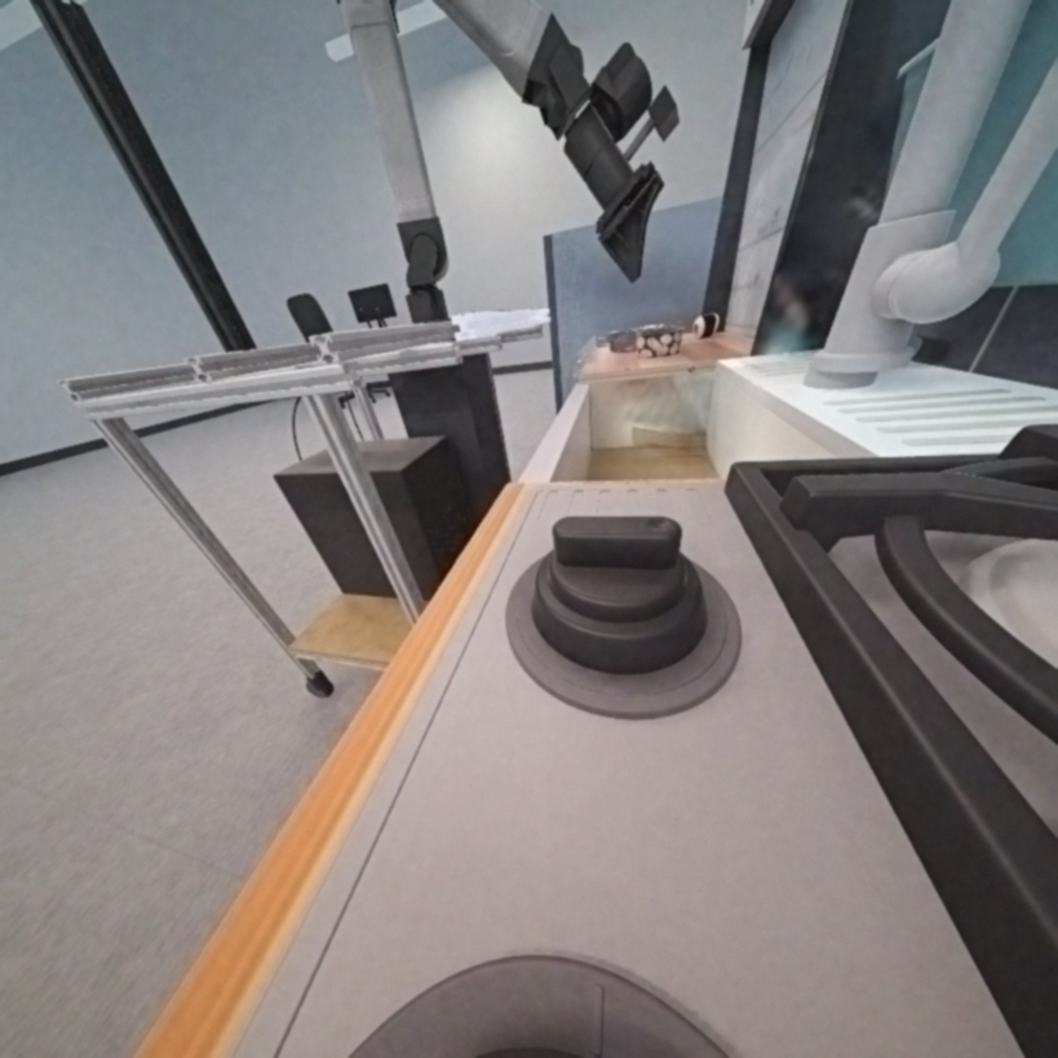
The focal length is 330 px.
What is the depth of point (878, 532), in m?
0.06
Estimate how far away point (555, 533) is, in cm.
6.2
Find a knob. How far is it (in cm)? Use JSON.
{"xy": [588, 594], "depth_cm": 5.7}
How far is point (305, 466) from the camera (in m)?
0.54
